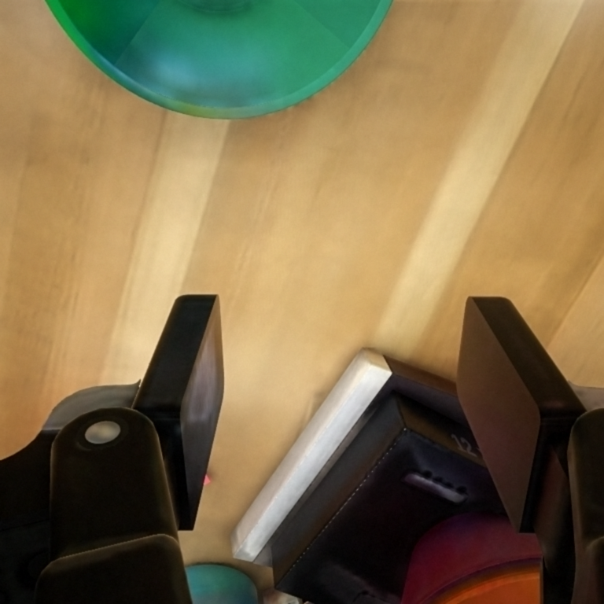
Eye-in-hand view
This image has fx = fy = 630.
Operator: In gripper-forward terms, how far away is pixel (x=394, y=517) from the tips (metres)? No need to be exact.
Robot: The forward offset of pixel (x=394, y=517) from the gripper's fingertips along the gripper's pointing direction is 0.15 m.
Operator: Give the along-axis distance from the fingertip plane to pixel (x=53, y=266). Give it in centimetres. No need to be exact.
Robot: The fingertips would come level with pixel (x=53, y=266) after a forward move of 17 cm.
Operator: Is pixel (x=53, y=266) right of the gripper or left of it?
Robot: Horizontally, pixel (x=53, y=266) is offset from the gripper to the left.
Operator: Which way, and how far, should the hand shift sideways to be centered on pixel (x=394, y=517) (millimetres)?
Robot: The sideways correction needed to align the end effector with pixel (x=394, y=517) is 43 mm right.
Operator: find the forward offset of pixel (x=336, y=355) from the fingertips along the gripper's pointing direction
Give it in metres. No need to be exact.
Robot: The remaining forward travel before the fingers are even with pixel (x=336, y=355) is 0.19 m.
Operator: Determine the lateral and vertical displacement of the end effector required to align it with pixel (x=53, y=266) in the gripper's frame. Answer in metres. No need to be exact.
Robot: In the end effector's frame, pointing the fingers straight at pixel (x=53, y=266) calls for a shift of 0.12 m left and 0.06 m down.
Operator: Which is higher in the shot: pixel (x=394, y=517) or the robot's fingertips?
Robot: In the shot, the robot's fingertips appear higher than pixel (x=394, y=517).
